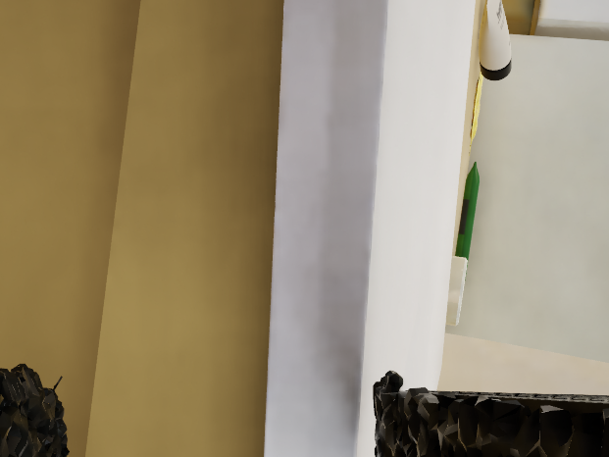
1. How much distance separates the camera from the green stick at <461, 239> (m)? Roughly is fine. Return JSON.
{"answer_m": 0.82}
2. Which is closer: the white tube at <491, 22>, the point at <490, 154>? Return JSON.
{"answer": "white tube at <491, 22>"}
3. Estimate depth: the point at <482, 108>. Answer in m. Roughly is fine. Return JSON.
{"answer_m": 0.87}
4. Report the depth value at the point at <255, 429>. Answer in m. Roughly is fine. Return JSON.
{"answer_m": 0.15}
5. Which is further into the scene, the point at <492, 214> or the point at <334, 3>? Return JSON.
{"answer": "point at <492, 214>"}
